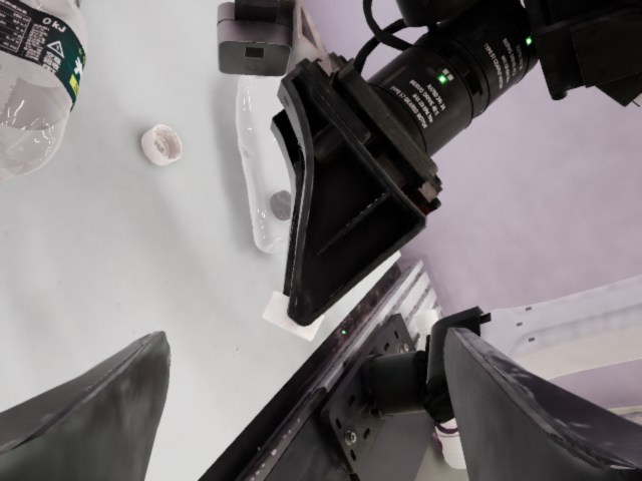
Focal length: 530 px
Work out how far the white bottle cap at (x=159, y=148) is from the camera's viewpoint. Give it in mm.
428 mm or so.
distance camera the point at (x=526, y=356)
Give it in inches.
17.7 in from the camera.
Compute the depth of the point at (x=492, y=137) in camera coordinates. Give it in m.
0.737 m, roughly.
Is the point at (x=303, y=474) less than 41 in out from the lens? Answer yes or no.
yes
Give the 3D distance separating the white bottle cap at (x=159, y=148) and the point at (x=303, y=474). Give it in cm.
About 30.2 cm apart.
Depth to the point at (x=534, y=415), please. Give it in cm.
The depth is 8.8 cm.
